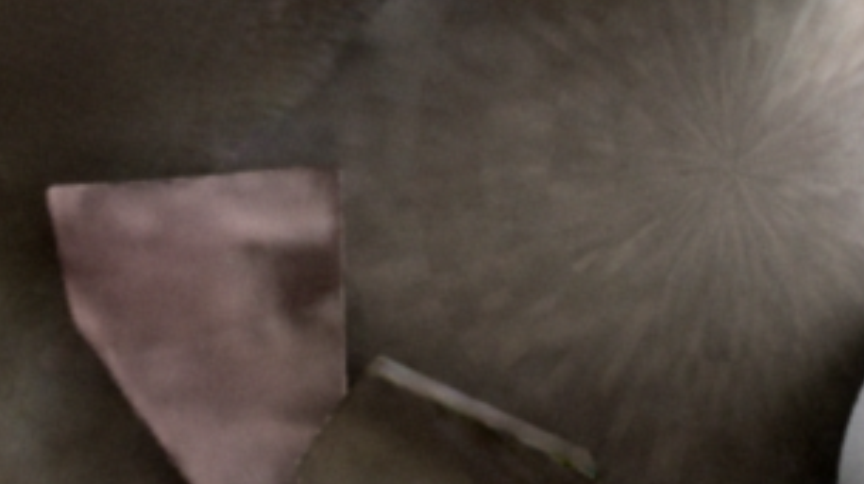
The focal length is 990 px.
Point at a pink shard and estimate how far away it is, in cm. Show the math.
Position in the image: (219, 375)
Edge pixels: (99, 361), (345, 342)
Size in pixels = √((345 − 99)² + (361 − 342)²) = 247 px
Actual size ≈ 3.1 cm
Distance from the camera = focal length × actual size ÷ size in pixels = 990 × 3.1 ÷ 247 = 12.4 cm
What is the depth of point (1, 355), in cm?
12.3
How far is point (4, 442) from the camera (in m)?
0.12
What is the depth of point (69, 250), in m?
0.12
